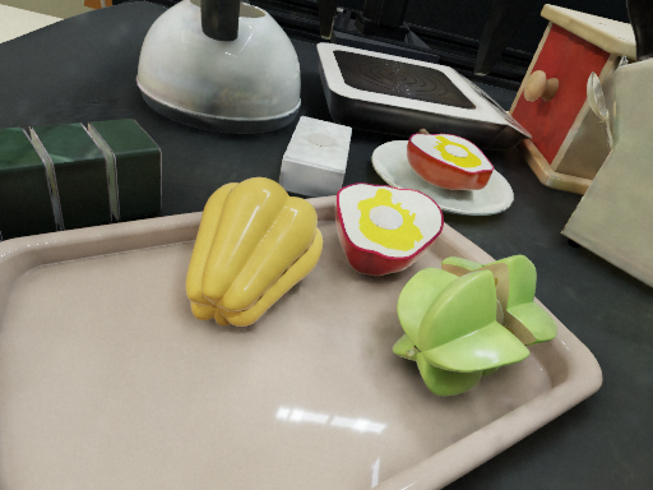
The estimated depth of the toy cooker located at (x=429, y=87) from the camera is 40.0 cm.
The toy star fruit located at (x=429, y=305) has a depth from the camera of 16.4 cm.
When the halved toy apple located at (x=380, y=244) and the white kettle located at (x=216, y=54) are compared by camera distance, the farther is the white kettle.
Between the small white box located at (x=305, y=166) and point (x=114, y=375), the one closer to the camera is point (x=114, y=375).
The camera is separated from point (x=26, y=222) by 19.1 cm.
